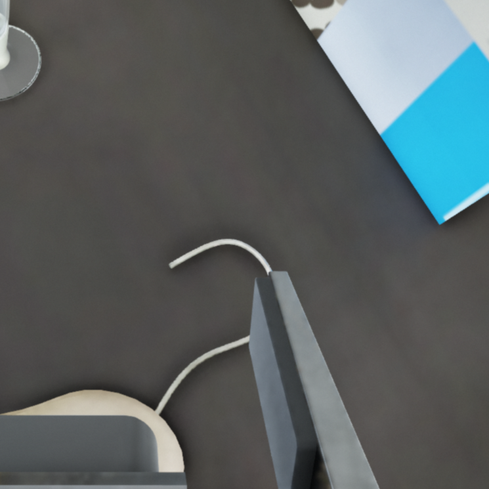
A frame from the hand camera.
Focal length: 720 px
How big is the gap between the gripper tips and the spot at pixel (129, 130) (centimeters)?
22.0 centimeters

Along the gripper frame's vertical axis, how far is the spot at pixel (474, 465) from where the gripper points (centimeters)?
14.9 centimeters down

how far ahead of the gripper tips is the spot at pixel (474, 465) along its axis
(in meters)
0.093 meters

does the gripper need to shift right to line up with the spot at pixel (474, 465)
yes

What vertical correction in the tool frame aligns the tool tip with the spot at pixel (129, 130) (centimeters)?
4.4 centimeters down

